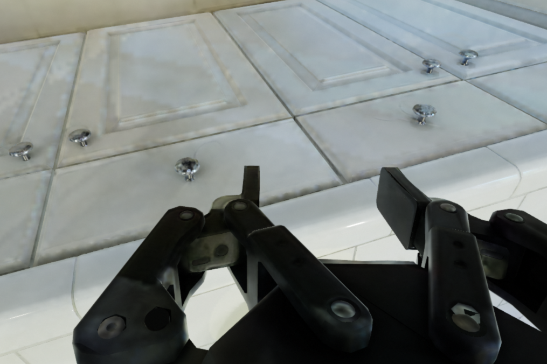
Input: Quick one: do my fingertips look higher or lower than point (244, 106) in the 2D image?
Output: lower
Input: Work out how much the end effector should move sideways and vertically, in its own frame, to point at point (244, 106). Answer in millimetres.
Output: left by 44mm, down by 50mm
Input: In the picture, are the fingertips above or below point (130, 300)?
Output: above
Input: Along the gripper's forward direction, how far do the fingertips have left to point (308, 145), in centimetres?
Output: 27.7cm
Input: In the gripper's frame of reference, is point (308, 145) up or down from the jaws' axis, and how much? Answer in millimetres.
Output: down by 77mm
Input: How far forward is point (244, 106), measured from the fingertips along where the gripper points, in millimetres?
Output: 381mm
